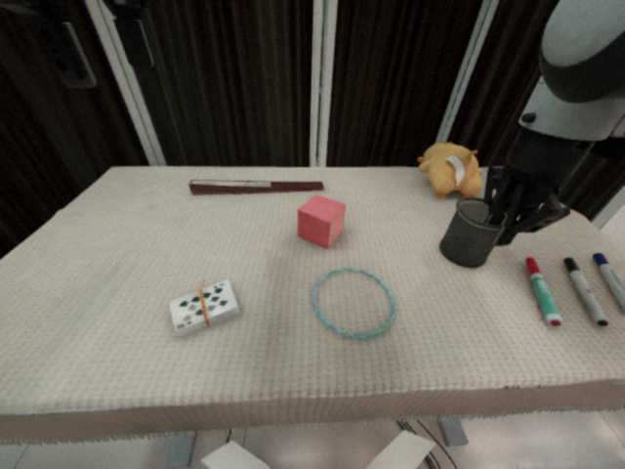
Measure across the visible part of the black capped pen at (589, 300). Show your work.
True span: about 10.6 cm
Edge pixels: (573, 270), (604, 326)
Span in pixels = sqrt((604 - 573)^2 + (326 - 270)^2) = 64 px
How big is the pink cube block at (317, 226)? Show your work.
True span: about 9.2 cm
Edge pixels: (312, 243), (327, 198)
Span in pixels = sqrt((327 - 312)^2 + (243 - 198)^2) = 47 px
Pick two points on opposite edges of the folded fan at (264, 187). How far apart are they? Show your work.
True span: about 32.6 cm
Edge pixels: (189, 187), (323, 187)
Span in pixels = 323 - 189 = 134 px
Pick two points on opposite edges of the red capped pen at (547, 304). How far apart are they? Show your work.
True span: about 9.8 cm
Edge pixels: (534, 273), (557, 326)
Span in pixels = sqrt((557 - 534)^2 + (326 - 273)^2) = 58 px
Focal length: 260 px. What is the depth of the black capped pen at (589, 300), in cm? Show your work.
Distance from the camera = focal length * true span / span in pixels = 260 * 10.6 / 64 = 43.1 cm
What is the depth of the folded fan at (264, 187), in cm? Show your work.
Distance from the camera = focal length * true span / span in pixels = 260 * 32.6 / 134 = 63.3 cm
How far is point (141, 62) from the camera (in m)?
0.258
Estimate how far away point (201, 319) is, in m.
0.359
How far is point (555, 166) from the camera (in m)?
0.312
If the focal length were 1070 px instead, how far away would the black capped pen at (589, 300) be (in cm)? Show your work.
Distance from the camera = focal length * true span / span in pixels = 1070 * 10.6 / 64 = 177.2 cm
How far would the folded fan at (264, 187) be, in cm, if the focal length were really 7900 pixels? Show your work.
Distance from the camera = focal length * true span / span in pixels = 7900 * 32.6 / 134 = 1921.9 cm
